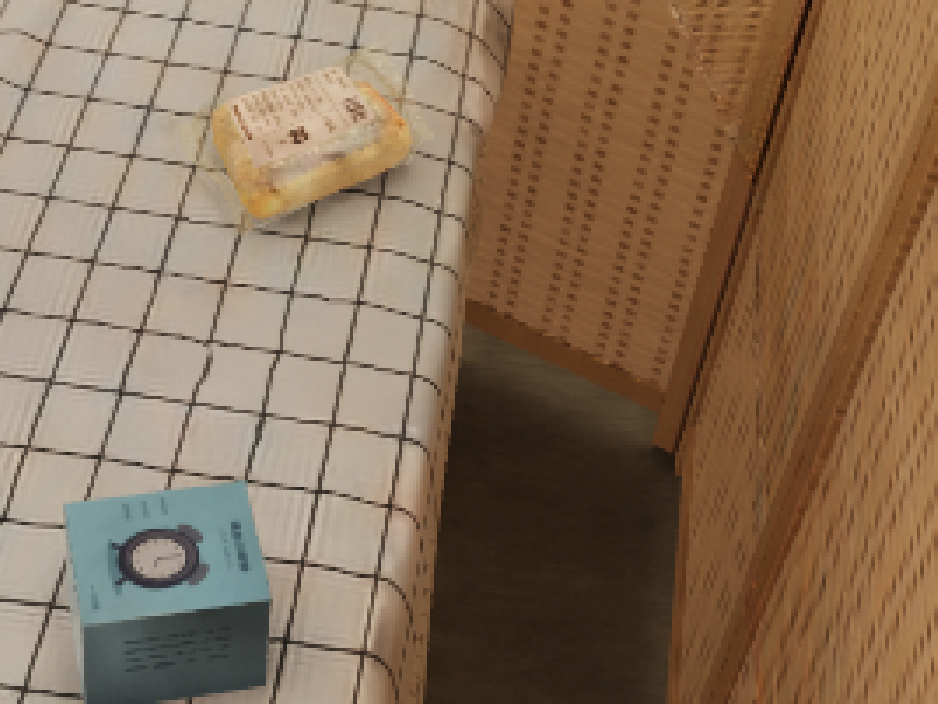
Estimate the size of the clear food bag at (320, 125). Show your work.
Physical size ≈ 13.6 cm
Endpoints: (210, 176), (409, 86)
Size in pixels = √((409 − 210)² + (176 − 86)²) = 218 px
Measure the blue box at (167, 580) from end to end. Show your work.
Physical size ≈ 9.8 cm
Endpoints: (154, 490), (184, 699)
Size in pixels = √((184 − 154)² + (699 − 490)²) = 211 px
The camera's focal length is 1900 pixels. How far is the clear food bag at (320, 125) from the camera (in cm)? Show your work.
Depth = focal length × physical size / size in pixels = 1900 × 13.6 / 218 = 118.5 cm
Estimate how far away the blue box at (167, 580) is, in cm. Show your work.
Depth = focal length × physical size / size in pixels = 1900 × 9.8 / 211 = 88.2 cm
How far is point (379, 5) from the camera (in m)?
1.296
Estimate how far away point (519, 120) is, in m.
1.864
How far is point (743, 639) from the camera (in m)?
1.401
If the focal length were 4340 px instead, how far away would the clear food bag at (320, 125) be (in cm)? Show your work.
Depth = focal length × physical size / size in pixels = 4340 × 13.6 / 218 = 270.8 cm
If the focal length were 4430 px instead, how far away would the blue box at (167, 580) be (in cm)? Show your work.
Depth = focal length × physical size / size in pixels = 4430 × 9.8 / 211 = 205.8 cm
